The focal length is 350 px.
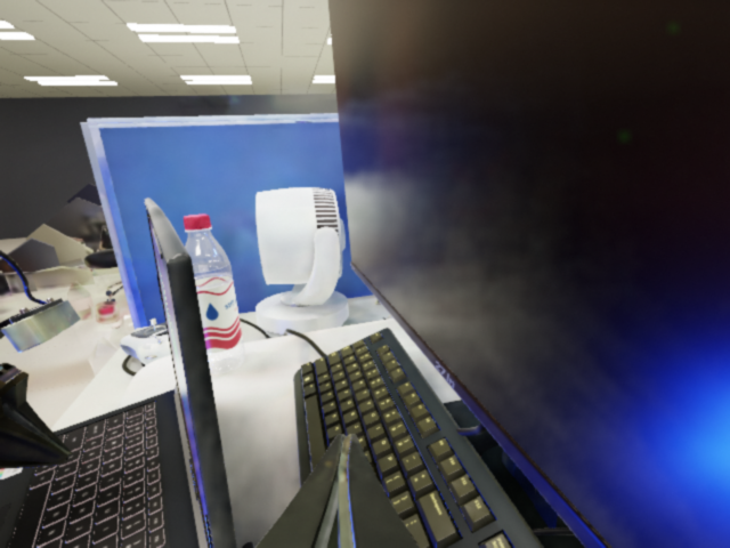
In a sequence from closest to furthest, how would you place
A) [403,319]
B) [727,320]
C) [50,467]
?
[727,320], [403,319], [50,467]

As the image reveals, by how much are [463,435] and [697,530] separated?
21.1 centimetres

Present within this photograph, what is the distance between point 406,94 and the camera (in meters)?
0.237

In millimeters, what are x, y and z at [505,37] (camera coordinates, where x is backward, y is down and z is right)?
(-137, -91, 54)

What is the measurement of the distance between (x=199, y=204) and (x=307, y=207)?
0.298 metres

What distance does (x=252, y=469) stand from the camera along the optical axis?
1.134ft

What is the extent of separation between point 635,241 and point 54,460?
0.417m

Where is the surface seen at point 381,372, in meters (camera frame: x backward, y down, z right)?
(-0.413, 0.115, 0.019)

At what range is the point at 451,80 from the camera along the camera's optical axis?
0.180 meters

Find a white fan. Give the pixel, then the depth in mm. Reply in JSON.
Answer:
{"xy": [309, 247], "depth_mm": 660}

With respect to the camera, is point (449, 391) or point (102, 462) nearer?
point (102, 462)

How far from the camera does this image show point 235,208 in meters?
0.818

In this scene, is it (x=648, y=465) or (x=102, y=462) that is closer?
(x=648, y=465)

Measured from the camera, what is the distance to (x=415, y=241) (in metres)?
0.259

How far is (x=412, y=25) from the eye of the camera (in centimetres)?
21.4

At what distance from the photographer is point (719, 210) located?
78 mm

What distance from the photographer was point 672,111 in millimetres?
85

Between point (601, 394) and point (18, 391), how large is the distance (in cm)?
40.7
